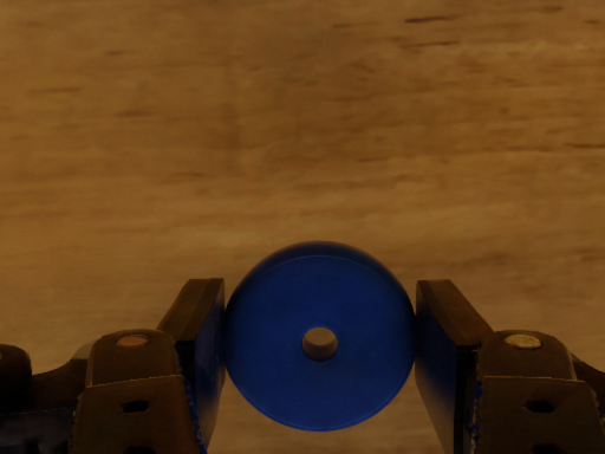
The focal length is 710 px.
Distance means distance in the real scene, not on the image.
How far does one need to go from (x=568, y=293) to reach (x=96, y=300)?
0.13 metres

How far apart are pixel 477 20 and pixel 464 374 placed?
10.7cm

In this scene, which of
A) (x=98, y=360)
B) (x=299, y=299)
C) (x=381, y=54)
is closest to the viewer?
(x=98, y=360)

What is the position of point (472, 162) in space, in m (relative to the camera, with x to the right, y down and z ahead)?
(0.045, -0.017, 0.186)

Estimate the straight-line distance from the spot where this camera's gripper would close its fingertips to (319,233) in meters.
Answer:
0.05

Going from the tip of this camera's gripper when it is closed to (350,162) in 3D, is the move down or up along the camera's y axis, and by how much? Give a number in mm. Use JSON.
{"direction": "up", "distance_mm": 37}

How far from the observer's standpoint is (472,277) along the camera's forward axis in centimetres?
19.2

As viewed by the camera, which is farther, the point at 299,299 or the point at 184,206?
the point at 184,206

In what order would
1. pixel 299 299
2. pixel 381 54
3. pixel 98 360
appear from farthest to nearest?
1. pixel 381 54
2. pixel 299 299
3. pixel 98 360

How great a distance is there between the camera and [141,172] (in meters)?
0.19

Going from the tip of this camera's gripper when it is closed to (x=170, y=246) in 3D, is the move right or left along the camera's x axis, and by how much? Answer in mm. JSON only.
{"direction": "left", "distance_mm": 39}

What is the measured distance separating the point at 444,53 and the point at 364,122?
0.03 m

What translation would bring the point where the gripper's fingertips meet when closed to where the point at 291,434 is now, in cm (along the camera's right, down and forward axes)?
(-0.6, 3.9, 5.8)

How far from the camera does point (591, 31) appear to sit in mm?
180

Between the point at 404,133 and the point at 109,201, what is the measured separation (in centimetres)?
8.0

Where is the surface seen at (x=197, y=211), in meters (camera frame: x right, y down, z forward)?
(-0.028, -0.004, 0.189)

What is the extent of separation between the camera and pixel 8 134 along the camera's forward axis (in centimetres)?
18.5

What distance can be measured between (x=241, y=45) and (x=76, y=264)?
7.4 centimetres

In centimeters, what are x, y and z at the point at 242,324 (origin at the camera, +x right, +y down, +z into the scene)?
(-1.1, 1.9, 13.5)

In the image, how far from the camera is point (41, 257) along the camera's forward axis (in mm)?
191

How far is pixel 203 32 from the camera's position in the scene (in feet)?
0.59

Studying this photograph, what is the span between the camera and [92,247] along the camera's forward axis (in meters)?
0.19

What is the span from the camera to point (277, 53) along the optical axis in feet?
0.59

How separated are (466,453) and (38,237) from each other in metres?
0.13

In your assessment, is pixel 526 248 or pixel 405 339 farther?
pixel 526 248

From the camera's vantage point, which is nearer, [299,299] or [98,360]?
[98,360]

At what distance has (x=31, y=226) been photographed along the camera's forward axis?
0.19 meters
